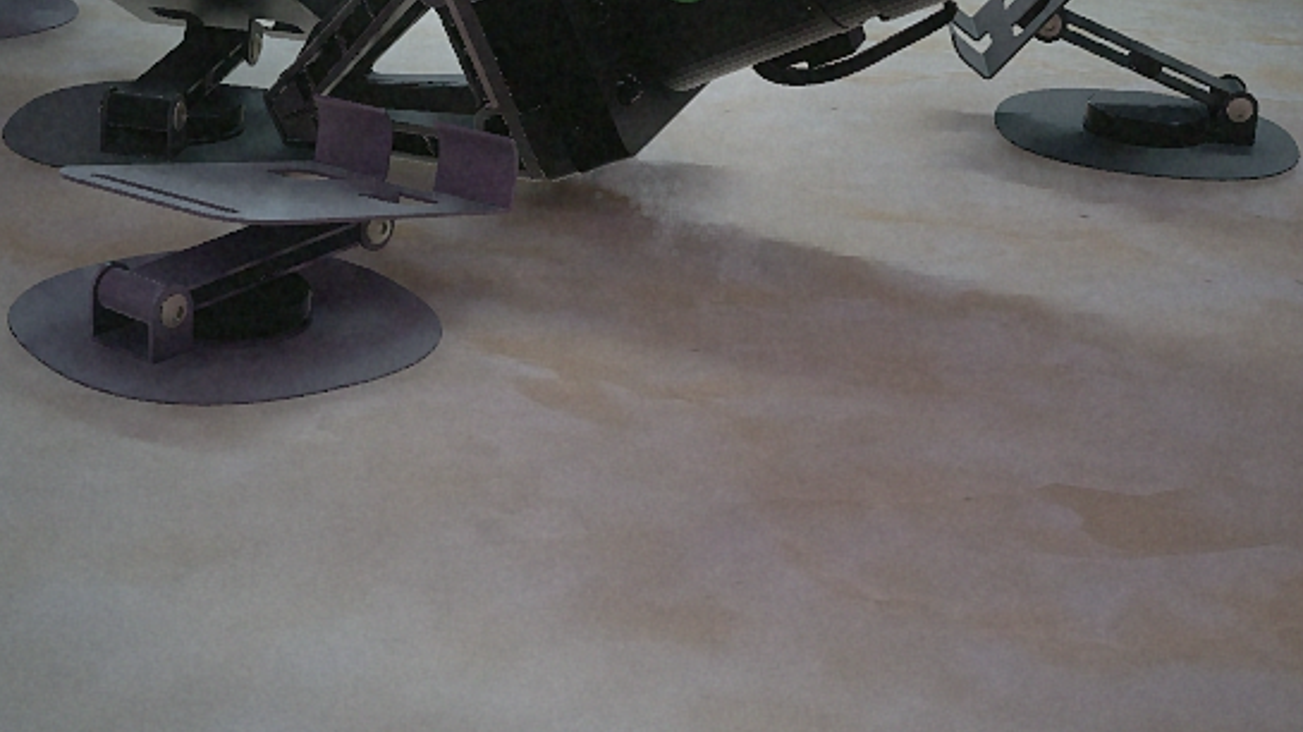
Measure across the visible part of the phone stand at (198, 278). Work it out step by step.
Physical span ≈ 10.9 cm
Edge pixels: (12, 333), (515, 187)
Span in pixels = sqrt((515 - 12)^2 + (333 - 187)^2) = 524 px
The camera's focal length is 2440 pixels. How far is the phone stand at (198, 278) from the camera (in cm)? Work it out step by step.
Distance = focal length * physical span / span in pixels = 2440 * 10.9 / 524 = 50.8 cm
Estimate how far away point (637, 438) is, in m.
0.462
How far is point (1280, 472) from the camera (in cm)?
46.7
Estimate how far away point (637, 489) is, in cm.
44.1
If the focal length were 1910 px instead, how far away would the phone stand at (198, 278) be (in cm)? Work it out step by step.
Distance = focal length * physical span / span in pixels = 1910 * 10.9 / 524 = 39.7 cm
